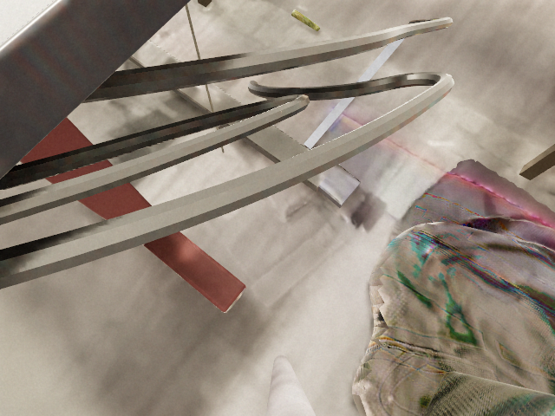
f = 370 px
Between the spot at pixel (97, 141) and the spot at pixel (212, 374), how far is it, in inches?
Answer: 25.9
Please tell me the depth of the spot at pixel (97, 141) as seen from the camera. (Unit: inches)
Answer: 38.9
Taking depth into account, what's the distance between the spot at pixel (486, 120) and the spot at pixel (353, 139), in inches?
Answer: 40.7
What is the depth value of the spot at pixel (167, 72), in inches?
Answer: 4.6
Quick one: depth of the spot at pixel (491, 29), in inches?
Answer: 44.2
